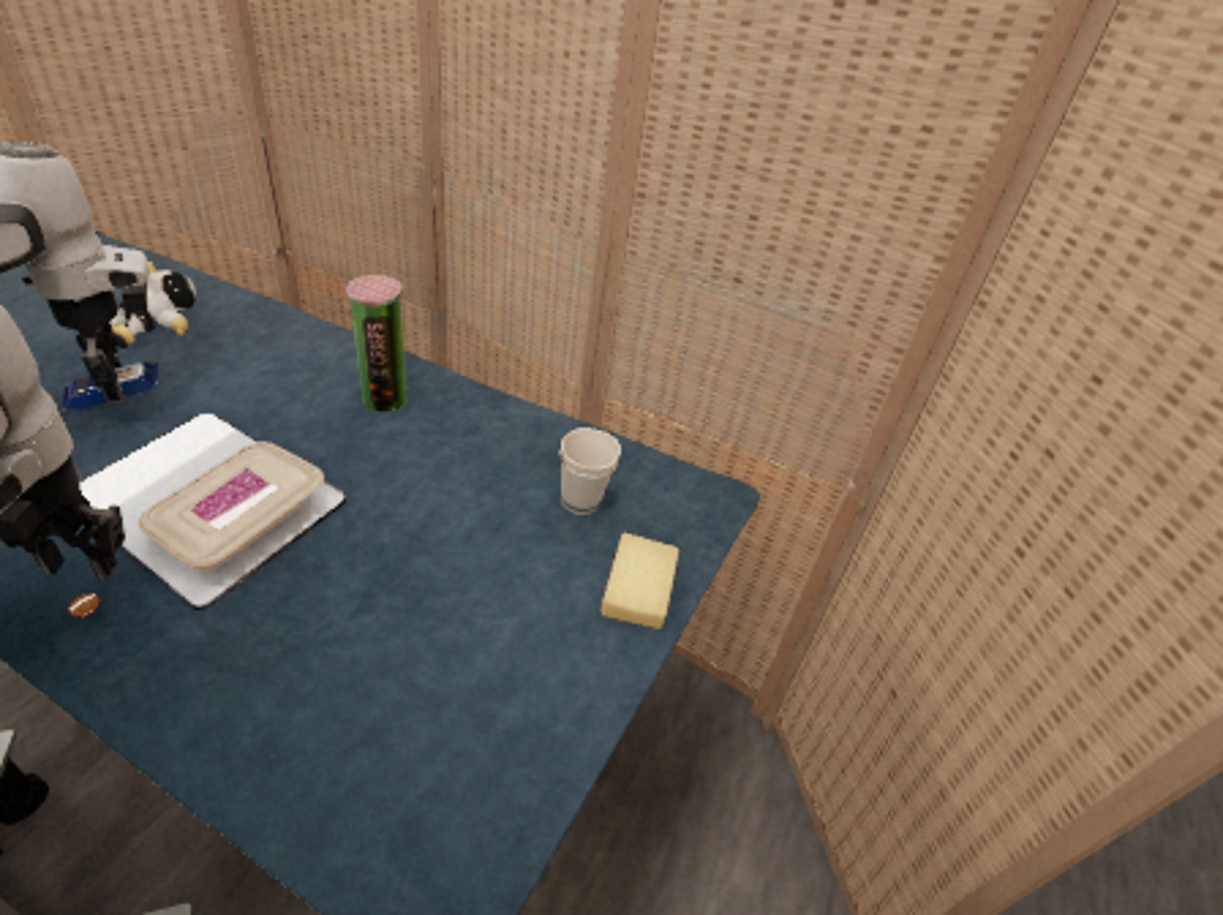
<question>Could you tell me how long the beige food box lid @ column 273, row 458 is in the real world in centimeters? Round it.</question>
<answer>19</answer>
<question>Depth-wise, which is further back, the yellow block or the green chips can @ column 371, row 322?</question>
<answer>green chips can</answer>
